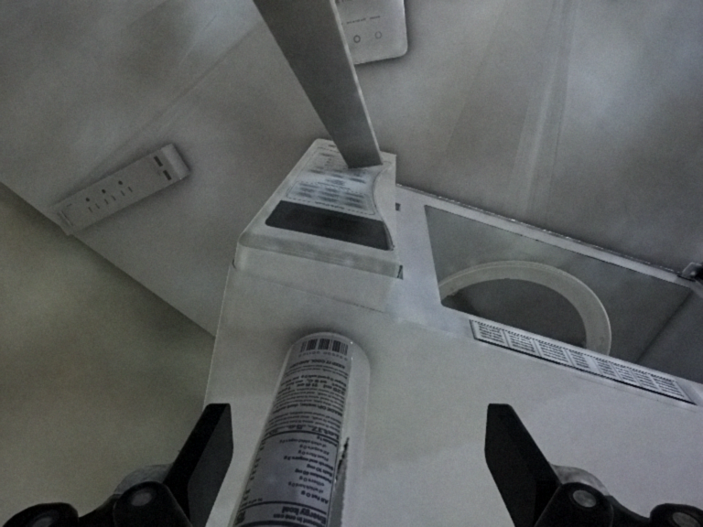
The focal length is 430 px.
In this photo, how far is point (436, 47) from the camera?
473 millimetres

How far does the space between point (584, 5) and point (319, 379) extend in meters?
0.467

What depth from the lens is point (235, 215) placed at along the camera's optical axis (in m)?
0.590

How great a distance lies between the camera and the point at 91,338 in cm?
58.0

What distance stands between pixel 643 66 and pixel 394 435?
466 millimetres

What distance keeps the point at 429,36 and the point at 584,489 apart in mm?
478

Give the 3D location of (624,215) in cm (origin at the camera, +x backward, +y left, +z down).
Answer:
(-54.1, -34.4, -6.0)

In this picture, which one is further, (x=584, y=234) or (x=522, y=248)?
(x=584, y=234)

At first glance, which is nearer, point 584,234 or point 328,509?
point 328,509

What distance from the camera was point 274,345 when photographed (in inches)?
11.49

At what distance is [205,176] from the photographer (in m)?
0.568

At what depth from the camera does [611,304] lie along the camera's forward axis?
1.768 feet

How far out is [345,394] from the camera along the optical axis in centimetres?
23.4

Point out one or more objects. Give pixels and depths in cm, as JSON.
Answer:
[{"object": "silver can", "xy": [298, 462], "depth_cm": 19.1}, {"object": "white power strip", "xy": [86, 209], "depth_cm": 57.2}, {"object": "white desk lamp", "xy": [312, 56], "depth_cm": 23.1}]

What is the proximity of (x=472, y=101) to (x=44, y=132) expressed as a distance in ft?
1.783

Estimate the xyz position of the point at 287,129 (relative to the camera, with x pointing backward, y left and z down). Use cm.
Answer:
(-53.0, 7.8, -16.5)

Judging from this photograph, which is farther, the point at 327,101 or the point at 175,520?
the point at 327,101

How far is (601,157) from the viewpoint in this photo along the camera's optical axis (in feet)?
1.678
